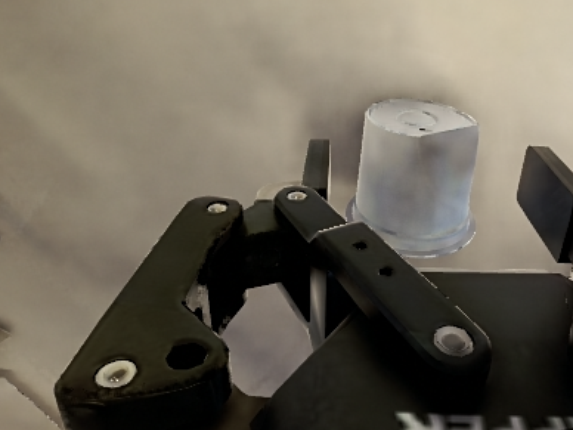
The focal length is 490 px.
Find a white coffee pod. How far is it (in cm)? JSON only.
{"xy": [409, 207], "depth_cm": 16.9}
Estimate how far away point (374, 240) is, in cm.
9.7
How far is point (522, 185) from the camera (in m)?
0.168
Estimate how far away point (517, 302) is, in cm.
9.3
